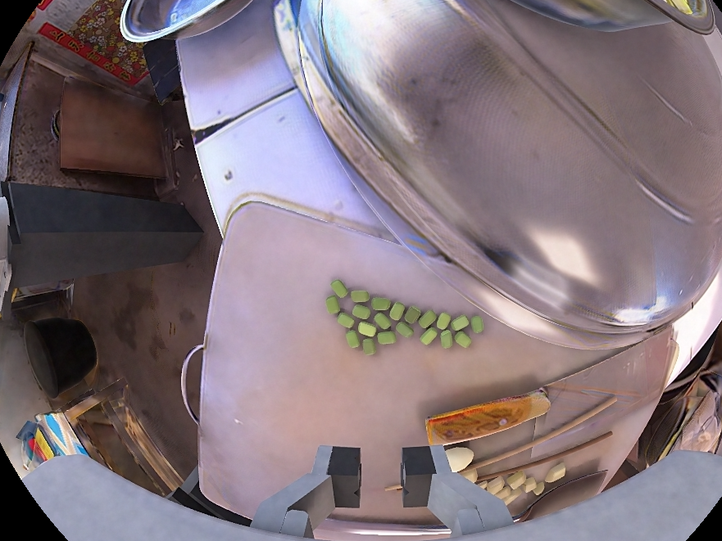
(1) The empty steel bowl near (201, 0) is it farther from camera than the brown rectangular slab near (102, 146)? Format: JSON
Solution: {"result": false}
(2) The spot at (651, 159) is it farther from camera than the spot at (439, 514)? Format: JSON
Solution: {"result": true}
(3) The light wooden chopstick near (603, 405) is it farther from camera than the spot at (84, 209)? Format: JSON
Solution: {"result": false}
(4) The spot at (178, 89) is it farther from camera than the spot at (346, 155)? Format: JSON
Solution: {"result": true}
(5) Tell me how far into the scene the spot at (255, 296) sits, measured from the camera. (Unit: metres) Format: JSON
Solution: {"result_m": 0.200}
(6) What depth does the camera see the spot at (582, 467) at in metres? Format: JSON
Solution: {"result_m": 0.205}
